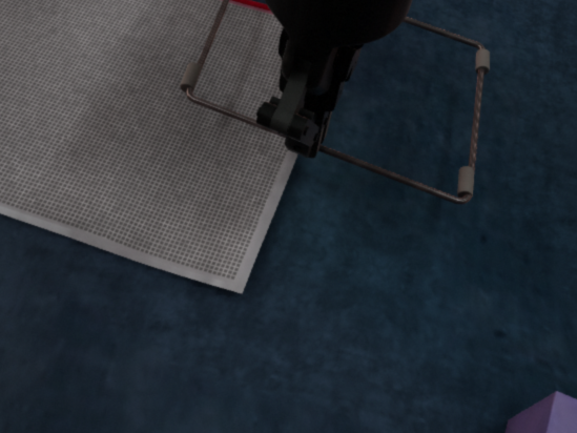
1. How far is the spot at x=307, y=100 from where the picture was taken? Answer in inches.
14.7
2. Is the spot at x=241, y=231 nearer than 10 inches to the camera or not?
No
3. How far does the camera sit from the spot at x=211, y=18? Answer in inches.
21.4
4. How far from the spot at x=211, y=18 is the spot at x=103, y=97? Answer in inches.
4.5
5. Estimate how far from the lens the spot at x=110, y=63 is. Answer in inches.
20.2
6. How far is the spot at x=307, y=100 away from the spot at x=97, y=97? Answer in inches.
7.7
7. How far is the spot at x=97, y=97 from me, looking through this camera? Answer in inches.
19.5
8. So how far away from us is the spot at x=156, y=3 in this picture? Answer in inches.
21.5
